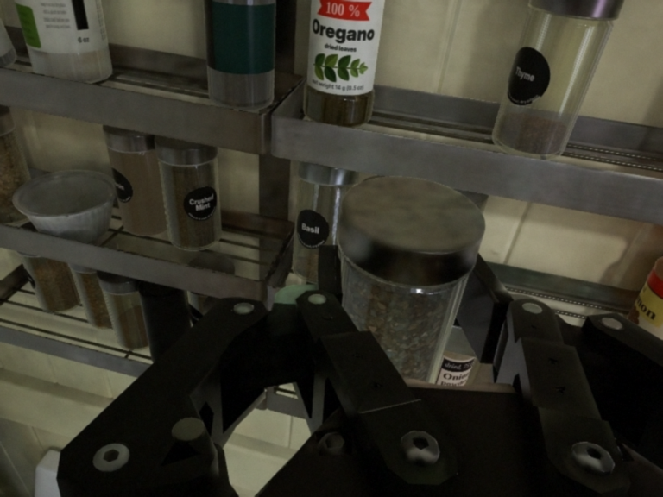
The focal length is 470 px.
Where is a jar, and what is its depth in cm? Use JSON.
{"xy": [186, 198], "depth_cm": 35.5}
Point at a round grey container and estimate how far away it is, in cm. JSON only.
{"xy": [68, 211], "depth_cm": 41.3}
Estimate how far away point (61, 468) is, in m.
0.072
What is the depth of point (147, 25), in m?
0.341
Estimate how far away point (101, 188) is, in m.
0.407
